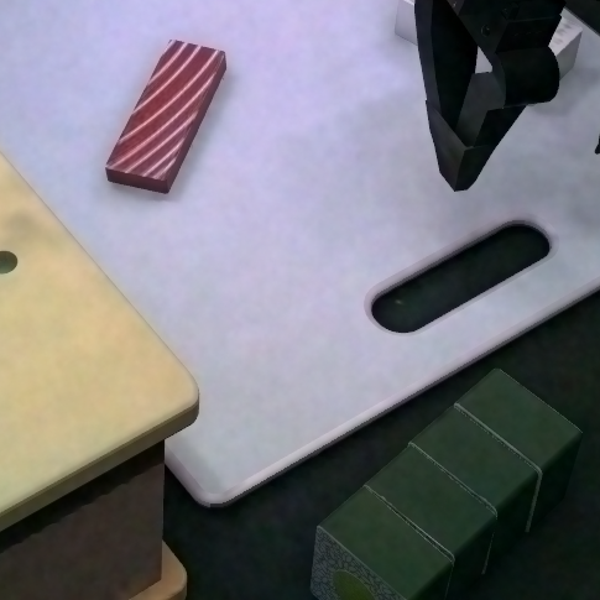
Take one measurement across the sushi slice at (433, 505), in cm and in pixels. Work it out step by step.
Real size ≈ 4.6 cm
Edge pixels: (397, 455), (481, 572)
Apparent size = √((481 - 397)² + (572 - 455)²) = 144 px
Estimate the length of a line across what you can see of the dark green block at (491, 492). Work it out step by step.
Real size ≈ 5.0 cm
Edge pixels: (445, 410), (519, 540)
Apparent size = √((519 - 445)² + (540 - 410)²) = 150 px
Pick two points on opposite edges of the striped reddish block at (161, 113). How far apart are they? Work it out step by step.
Real size ≈ 2.7 cm
Edge pixels: (137, 101), (197, 131)
Apparent size = √((197 - 137)² + (131 - 101)²) = 67 px
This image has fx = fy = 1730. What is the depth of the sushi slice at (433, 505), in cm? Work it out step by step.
Depth = focal length × real size / apparent size = 1730 × 4.6 / 144 = 55.3 cm
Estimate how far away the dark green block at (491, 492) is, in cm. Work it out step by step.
Depth = focal length × real size / apparent size = 1730 × 5.0 / 150 = 57.7 cm
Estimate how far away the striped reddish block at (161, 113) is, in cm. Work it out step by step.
Depth = focal length × real size / apparent size = 1730 × 2.7 / 67 = 69.7 cm
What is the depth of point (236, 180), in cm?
67.4
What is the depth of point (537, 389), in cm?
61.7
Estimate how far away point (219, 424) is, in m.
0.590
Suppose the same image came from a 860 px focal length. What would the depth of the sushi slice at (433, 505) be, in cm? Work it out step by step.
Depth = focal length × real size / apparent size = 860 × 4.6 / 144 = 27.5 cm
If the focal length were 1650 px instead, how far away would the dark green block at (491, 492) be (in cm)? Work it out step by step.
Depth = focal length × real size / apparent size = 1650 × 5.0 / 150 = 55.0 cm
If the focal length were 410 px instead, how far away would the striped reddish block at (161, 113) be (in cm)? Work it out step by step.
Depth = focal length × real size / apparent size = 410 × 2.7 / 67 = 16.5 cm
